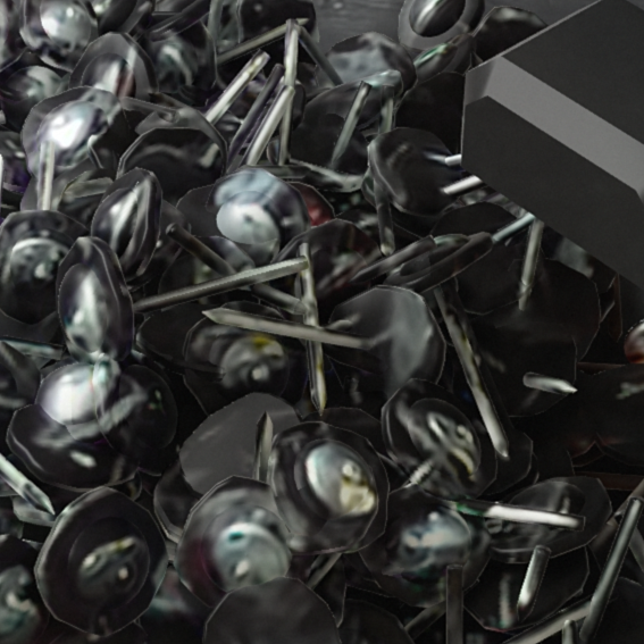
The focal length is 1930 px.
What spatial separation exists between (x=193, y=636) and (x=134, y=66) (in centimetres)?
16.3

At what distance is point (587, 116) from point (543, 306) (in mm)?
85

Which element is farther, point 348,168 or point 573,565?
point 348,168

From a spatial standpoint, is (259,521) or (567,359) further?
(567,359)

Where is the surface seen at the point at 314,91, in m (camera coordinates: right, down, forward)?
(-0.002, -0.062, 0.518)

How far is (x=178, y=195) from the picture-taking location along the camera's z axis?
438mm

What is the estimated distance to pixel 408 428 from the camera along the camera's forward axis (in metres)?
0.389

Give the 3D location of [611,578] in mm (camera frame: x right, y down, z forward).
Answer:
(58, 51, 387)

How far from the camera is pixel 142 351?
402 mm

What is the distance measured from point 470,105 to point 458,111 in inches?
4.79

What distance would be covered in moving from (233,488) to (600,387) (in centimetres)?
11.5

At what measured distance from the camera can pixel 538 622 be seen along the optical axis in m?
0.395

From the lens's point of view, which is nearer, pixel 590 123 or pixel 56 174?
pixel 590 123

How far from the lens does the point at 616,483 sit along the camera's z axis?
1.439 feet

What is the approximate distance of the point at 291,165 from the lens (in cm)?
48.2

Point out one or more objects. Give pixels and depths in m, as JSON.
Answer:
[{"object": "roofing nail", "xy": [83, 115], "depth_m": 0.462}]

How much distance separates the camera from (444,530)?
382mm

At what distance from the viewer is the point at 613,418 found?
0.442m
